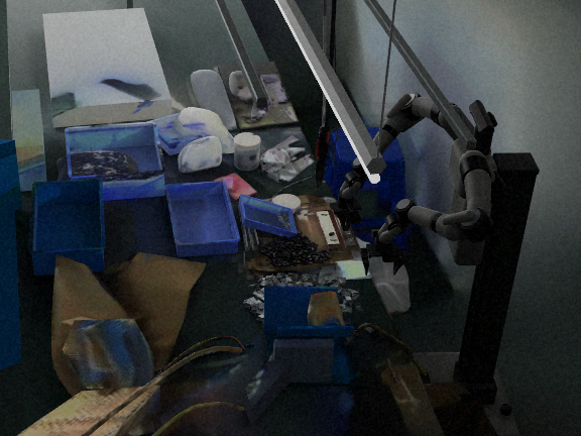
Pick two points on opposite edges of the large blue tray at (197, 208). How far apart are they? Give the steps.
Actual size ≈ 23.8 cm
Opposite edges: (171, 224), (233, 212)
Size in pixels = √((233 - 171)² + (224 - 212)²) = 63 px
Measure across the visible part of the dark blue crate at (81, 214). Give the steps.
Actual size ≈ 26.2 cm
Opposite edges: (30, 228), (104, 225)
Size in pixels = √((104 - 30)² + (228 - 225)²) = 74 px
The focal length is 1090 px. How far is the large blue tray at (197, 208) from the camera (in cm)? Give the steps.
Depth = focal length · actual size / size in pixels = 1090 · 23.8 / 63 = 411.8 cm
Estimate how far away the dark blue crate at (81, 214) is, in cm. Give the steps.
Depth = focal length · actual size / size in pixels = 1090 · 26.2 / 74 = 385.9 cm
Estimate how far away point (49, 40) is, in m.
5.105
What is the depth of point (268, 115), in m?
4.713
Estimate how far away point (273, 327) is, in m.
3.561
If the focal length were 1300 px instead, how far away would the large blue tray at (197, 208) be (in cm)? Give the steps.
Depth = focal length · actual size / size in pixels = 1300 · 23.8 / 63 = 491.1 cm
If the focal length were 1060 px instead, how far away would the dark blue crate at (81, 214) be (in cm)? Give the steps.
Depth = focal length · actual size / size in pixels = 1060 · 26.2 / 74 = 375.3 cm
